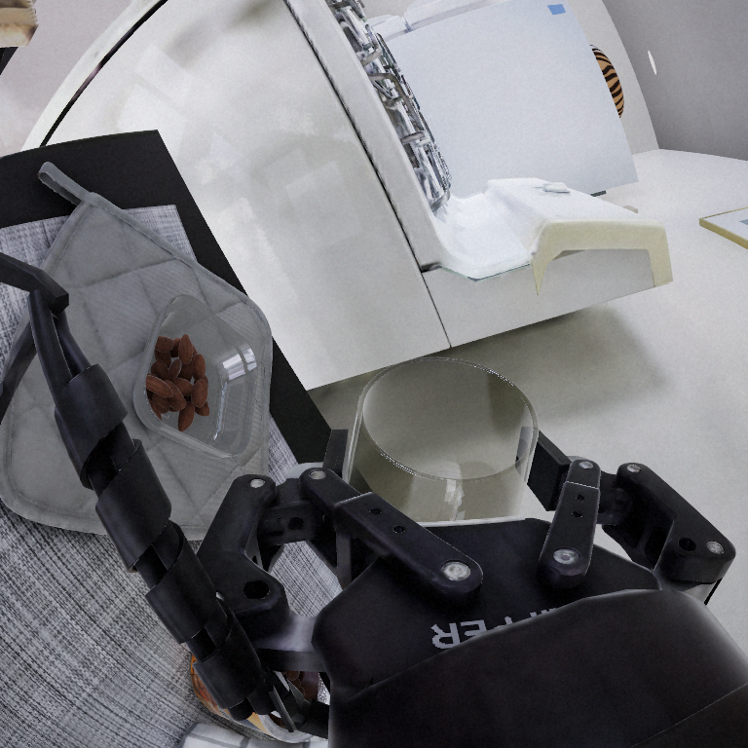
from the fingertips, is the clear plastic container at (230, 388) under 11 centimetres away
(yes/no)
No.
